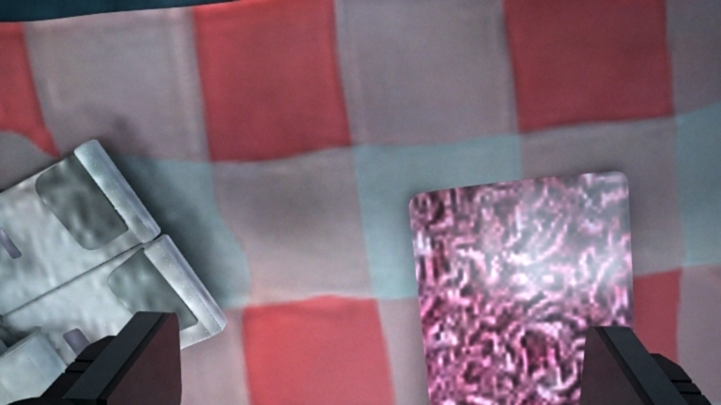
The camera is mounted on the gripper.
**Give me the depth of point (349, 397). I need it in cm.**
21.5 centimetres

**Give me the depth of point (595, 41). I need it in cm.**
19.1 centimetres

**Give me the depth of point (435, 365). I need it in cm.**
20.7 centimetres

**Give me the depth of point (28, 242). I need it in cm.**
20.3 centimetres

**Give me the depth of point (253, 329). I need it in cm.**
21.3 centimetres

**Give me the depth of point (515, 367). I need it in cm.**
21.0 centimetres

